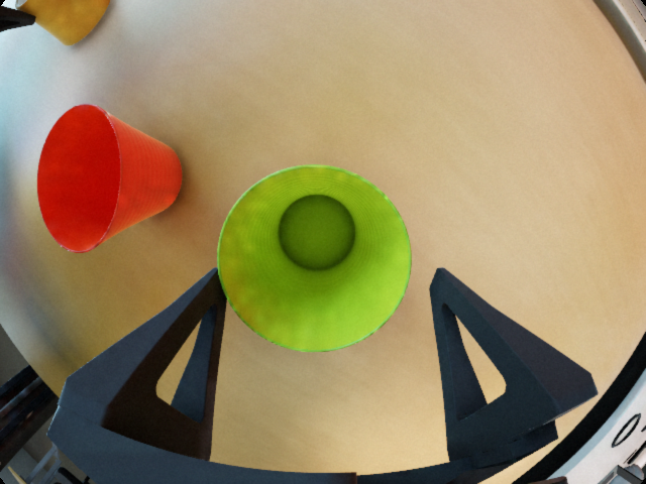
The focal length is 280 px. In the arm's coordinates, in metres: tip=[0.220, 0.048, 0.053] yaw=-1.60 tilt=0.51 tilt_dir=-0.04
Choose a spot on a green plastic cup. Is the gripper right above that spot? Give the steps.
Green plastic cup: pixel (350, 272)
Where the gripper would land: (326, 243)
Gap right in the image ~ 0.014 m
Gap up in the image ~ -0.013 m
Image right, in the arm's axes = (cos(yaw), sin(yaw)) = (cos(-1.60), sin(-1.60)) = (-0.029, -1.000)
Image up, in the arm's axes = (-sin(yaw), cos(yaw)) = (1.000, -0.029)
Move = gap right * image right + gap up * image up = 0.014 * (-0.029, -1.000) + (-0.013) * (1.000, -0.029) = (-0.013, -0.014) m
Goal = tip + move = (0.220, 0.048) + (-0.013, -0.014) = (0.207, 0.034) m
Distance to move = sqrt((-0.013)**2 + (-0.014)**2) = 0.019 m
Lined up (within 0.02 m)? 0.019 < 0.02, so yes
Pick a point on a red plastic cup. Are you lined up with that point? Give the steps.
Red plastic cup: pixel (115, 158)
Where the gripper would land: (326, 243)
Gap right in the image ~ -0.151 m
Gap up in the image ~ 0.066 m
Image right, in the arm's axes = (cos(yaw), sin(yaw)) = (cos(-1.60), sin(-1.60)) = (-0.029, -1.000)
Image up, in the arm's axes = (-sin(yaw), cos(yaw)) = (1.000, -0.029)
Move = gap right * image right + gap up * image up = -0.151 * (-0.029, -1.000) + 0.066 * (1.000, -0.029) = (0.070, 0.149) m
Goal = tip + move = (0.220, 0.048) + (0.070, 0.149) = (0.290, 0.197) m
Distance to move = sqrt(0.070**2 + 0.149**2) = 0.165 m
Lined up (within 0.02 m)? 0.165 >= 0.02, so no
